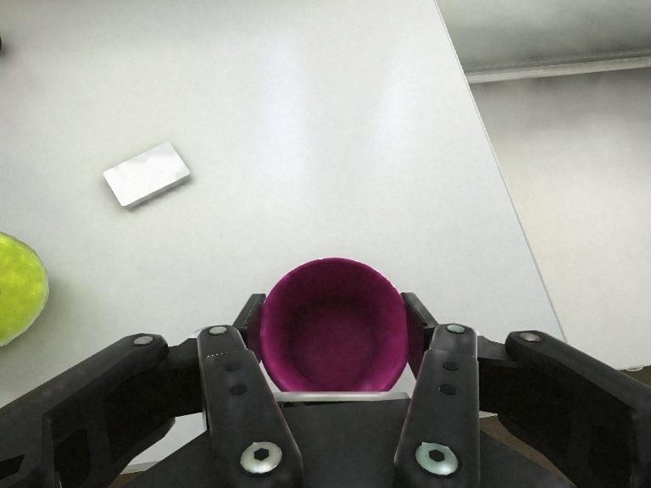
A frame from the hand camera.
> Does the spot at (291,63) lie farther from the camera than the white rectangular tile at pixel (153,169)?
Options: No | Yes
Yes
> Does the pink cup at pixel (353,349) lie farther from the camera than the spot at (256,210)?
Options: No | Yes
No
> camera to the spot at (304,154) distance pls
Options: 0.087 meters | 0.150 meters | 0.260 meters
0.260 meters
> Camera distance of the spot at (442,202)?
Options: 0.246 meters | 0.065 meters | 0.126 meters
0.246 meters
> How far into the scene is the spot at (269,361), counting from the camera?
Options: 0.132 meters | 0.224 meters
0.132 meters
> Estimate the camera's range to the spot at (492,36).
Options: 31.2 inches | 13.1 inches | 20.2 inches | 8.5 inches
20.2 inches
